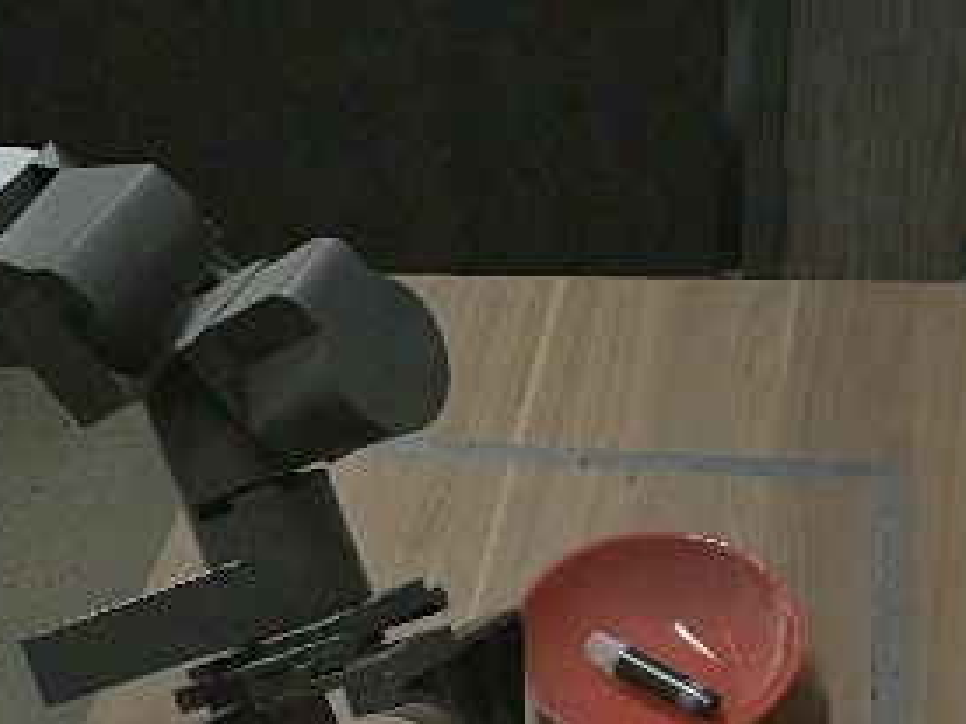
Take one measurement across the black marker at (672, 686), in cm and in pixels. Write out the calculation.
Physical size ≈ 6.3 cm
Endpoints: (619, 658), (716, 710)
Size in the image = √((716 - 619)² + (710 - 658)²) = 110 px
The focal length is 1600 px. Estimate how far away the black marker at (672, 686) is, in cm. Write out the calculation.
Depth = focal length × physical size / size in the image = 1600 × 6.3 / 110 = 91.6 cm
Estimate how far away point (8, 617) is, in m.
2.265
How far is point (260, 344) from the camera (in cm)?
54.4
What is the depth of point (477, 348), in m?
1.171
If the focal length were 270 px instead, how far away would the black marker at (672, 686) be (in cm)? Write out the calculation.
Depth = focal length × physical size / size in the image = 270 × 6.3 / 110 = 15.5 cm
